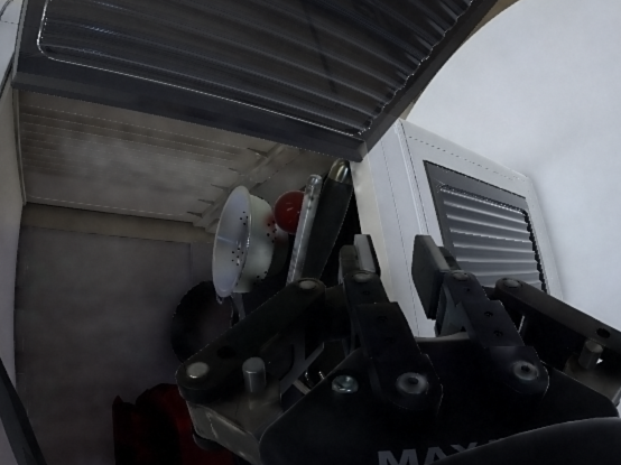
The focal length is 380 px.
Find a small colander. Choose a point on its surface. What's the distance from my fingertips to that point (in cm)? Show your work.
Where the fingertips would meet: at (388, 256), depth ≈ 17.1 cm
Small colander: at (251, 248), depth ≈ 29.8 cm
Ahead = object depth - fingertip depth = 29.8 - 17.1 = 12.7 cm
Right of the fingertips ≈ -8.7 cm
Down from the fingertips ≈ 0.9 cm
Distance = √(ahead² + right² + down²) = √(12.7² + (-8.7)² + 0.9²) = 15.4 cm
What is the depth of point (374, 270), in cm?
13.3
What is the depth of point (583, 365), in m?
0.085
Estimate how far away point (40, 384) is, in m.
0.271
